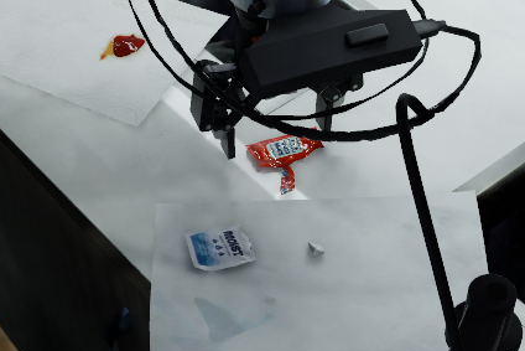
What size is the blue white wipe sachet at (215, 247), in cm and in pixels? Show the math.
Physical size ≈ 5.1 cm
Edges: (190, 254), (248, 240)
Apparent size = sqrt((248 - 190)^2 + (254 - 240)^2) = 60 px
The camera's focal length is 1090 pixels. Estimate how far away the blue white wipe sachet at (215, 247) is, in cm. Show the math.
Distance = focal length * physical size / apparent size = 1090 * 5.1 / 60 = 92.7 cm
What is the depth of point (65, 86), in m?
1.093
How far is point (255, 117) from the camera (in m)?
0.890
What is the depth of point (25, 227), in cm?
121.5
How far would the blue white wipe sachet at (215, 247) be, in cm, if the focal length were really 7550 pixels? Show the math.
Distance = focal length * physical size / apparent size = 7550 * 5.1 / 60 = 641.8 cm
